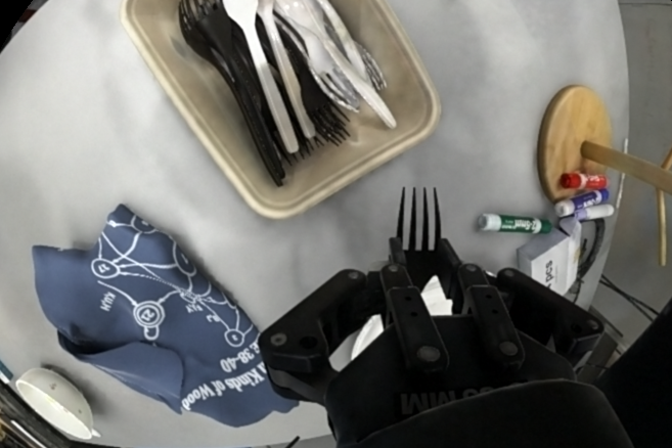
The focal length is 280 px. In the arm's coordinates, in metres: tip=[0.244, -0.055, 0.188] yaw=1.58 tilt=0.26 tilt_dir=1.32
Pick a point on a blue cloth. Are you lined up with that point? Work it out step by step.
Blue cloth: pixel (195, 329)
Where the gripper would land: (376, 202)
Gap right in the picture: about -0.204 m
Gap up in the picture: about -0.117 m
Picture right, in the arm's axes = (cos(yaw), sin(yaw)) = (cos(1.58), sin(1.58)) = (-0.009, 1.000)
Picture up, in the arm's axes = (-sin(yaw), cos(yaw)) = (-1.000, -0.009)
Move = gap right * picture right + gap up * picture up = -0.204 * (-0.009, 1.000) + (-0.117) * (-1.000, -0.009) = (0.119, -0.203) m
Goal = tip + move = (0.244, -0.055) + (0.119, -0.203) = (0.363, -0.258) m
Distance to move = sqrt(0.119^2 + (-0.203)^2) = 0.235 m
Lined up (within 0.02 m)? 0.235 >= 0.02, so no
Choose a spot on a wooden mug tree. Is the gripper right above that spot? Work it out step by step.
Wooden mug tree: pixel (581, 143)
Where the gripper would land: (376, 202)
Gap right in the picture: about 0.266 m
Gap up in the picture: about 0.073 m
Picture right, in the arm's axes = (cos(yaw), sin(yaw)) = (cos(1.58), sin(1.58)) = (-0.009, 1.000)
Picture up, in the arm's axes = (-sin(yaw), cos(yaw)) = (-1.000, -0.009)
Move = gap right * picture right + gap up * picture up = 0.266 * (-0.009, 1.000) + 0.073 * (-1.000, -0.009) = (-0.075, 0.265) m
Goal = tip + move = (0.244, -0.055) + (-0.075, 0.265) = (0.169, 0.210) m
Distance to move = sqrt((-0.075)^2 + 0.265^2) = 0.275 m
Lined up (within 0.02 m)? 0.275 >= 0.02, so no
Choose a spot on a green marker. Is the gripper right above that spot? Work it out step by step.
Green marker: pixel (491, 223)
Where the gripper would land: (376, 202)
Gap right in the picture: about 0.122 m
Gap up in the picture: about -0.025 m
Picture right, in the arm's axes = (cos(yaw), sin(yaw)) = (cos(1.58), sin(1.58)) = (-0.009, 1.000)
Picture up, in the arm's axes = (-sin(yaw), cos(yaw)) = (-1.000, -0.009)
Move = gap right * picture right + gap up * picture up = 0.122 * (-0.009, 1.000) + (-0.025) * (-1.000, -0.009) = (0.024, 0.122) m
Goal = tip + move = (0.244, -0.055) + (0.024, 0.122) = (0.268, 0.067) m
Distance to move = sqrt(0.024^2 + 0.122^2) = 0.124 m
Lined up (within 0.02 m)? 0.124 >= 0.02, so no
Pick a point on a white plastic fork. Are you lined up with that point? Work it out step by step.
White plastic fork: pixel (321, 65)
Where the gripper would land: (376, 202)
Gap right in the picture: about -0.045 m
Gap up in the picture: about 0.119 m
Picture right, in the arm's axes = (cos(yaw), sin(yaw)) = (cos(1.58), sin(1.58)) = (-0.009, 1.000)
Picture up, in the arm's axes = (-sin(yaw), cos(yaw)) = (-1.000, -0.009)
Move = gap right * picture right + gap up * picture up = -0.045 * (-0.009, 1.000) + 0.119 * (-1.000, -0.009) = (-0.119, -0.046) m
Goal = tip + move = (0.244, -0.055) + (-0.119, -0.046) = (0.125, -0.101) m
Distance to move = sqrt((-0.119)^2 + (-0.046)^2) = 0.128 m
Lined up (within 0.02 m)? 0.128 >= 0.02, so no
